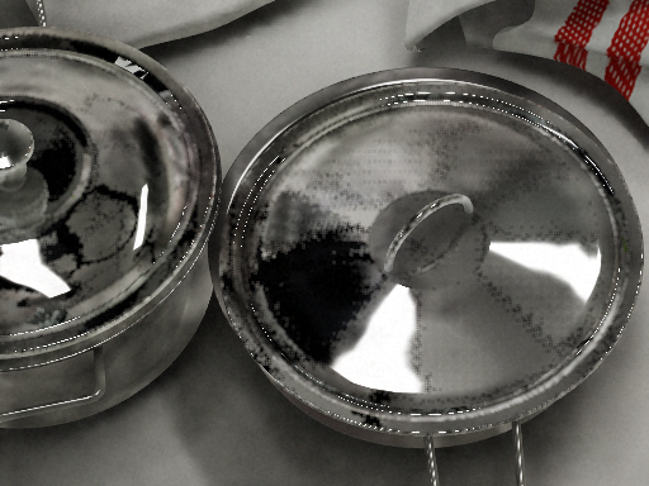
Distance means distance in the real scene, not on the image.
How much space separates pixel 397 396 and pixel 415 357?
1.0cm

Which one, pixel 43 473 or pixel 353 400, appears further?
pixel 43 473

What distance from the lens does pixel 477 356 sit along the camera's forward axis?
1.424 feet

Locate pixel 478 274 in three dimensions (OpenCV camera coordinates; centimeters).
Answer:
(3.5, 0.7, 44.3)

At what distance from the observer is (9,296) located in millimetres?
436

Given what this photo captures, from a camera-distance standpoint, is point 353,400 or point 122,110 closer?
point 353,400

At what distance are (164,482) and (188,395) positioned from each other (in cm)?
2.4

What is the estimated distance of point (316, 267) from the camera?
0.45 m

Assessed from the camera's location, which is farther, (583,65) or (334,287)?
(583,65)

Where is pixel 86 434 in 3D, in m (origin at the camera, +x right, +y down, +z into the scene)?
(-0.057, 0.046, 0.466)

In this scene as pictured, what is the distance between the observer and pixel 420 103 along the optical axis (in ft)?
1.57

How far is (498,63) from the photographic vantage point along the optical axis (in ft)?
1.71

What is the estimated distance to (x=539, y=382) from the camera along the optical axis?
16.97 inches

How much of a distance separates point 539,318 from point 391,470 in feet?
0.17

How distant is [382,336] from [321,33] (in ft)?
0.40

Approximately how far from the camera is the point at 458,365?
43.3cm

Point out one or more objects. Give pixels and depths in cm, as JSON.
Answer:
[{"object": "small steel pot", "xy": [98, 387], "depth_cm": 42.8}]

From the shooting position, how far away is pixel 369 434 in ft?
1.48
